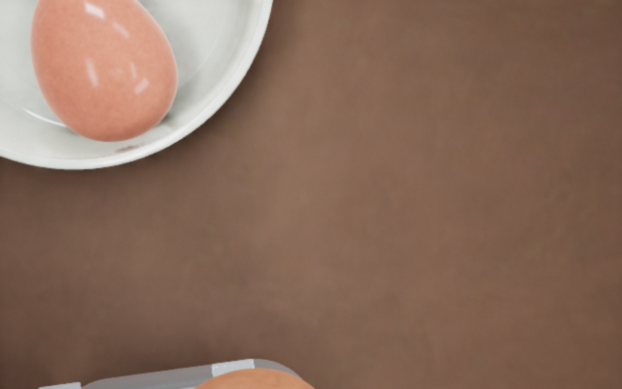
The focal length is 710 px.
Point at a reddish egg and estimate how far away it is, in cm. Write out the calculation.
Position in the image: (115, 97)
Opposite edges: (33, 70), (177, 70)
Size in the image = 177 − 33 = 144 px
Physical size ≈ 4.2 cm
Distance = focal length × physical size / size in the image = 710 × 4.2 / 144 = 20.7 cm
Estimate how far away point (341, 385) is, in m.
0.253
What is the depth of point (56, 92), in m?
0.204
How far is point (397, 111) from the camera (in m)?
0.245
